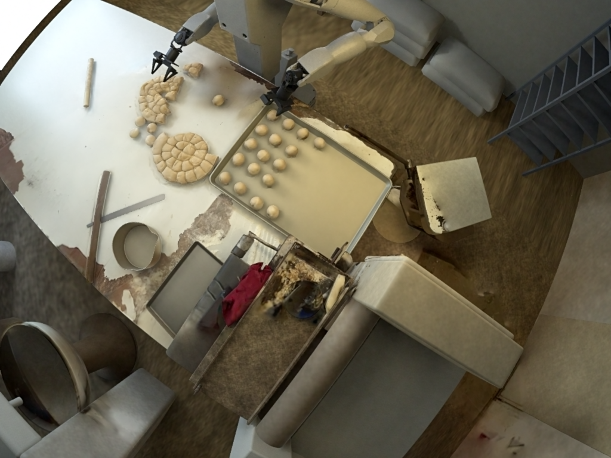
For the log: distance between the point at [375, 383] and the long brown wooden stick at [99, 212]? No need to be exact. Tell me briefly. Just about 141 cm.
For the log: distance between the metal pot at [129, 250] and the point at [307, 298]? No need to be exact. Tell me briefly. Just about 82 cm.
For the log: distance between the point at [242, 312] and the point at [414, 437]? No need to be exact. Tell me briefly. Just about 92 cm.
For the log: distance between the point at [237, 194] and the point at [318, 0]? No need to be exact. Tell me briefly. Just about 84 cm.
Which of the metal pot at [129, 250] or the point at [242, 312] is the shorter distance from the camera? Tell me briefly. The point at [242, 312], it seems.
